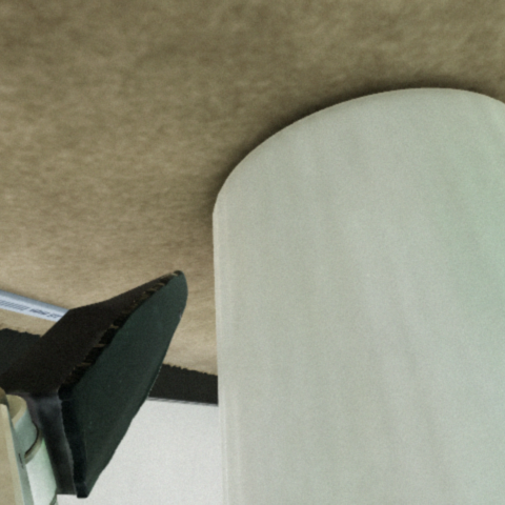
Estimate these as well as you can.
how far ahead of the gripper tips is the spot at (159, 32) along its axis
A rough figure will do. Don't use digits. Seven centimetres.
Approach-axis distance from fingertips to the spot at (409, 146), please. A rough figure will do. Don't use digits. Eight centimetres.
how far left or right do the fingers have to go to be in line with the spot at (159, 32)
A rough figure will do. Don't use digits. Left eight centimetres.
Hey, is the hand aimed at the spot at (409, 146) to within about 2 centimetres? No.
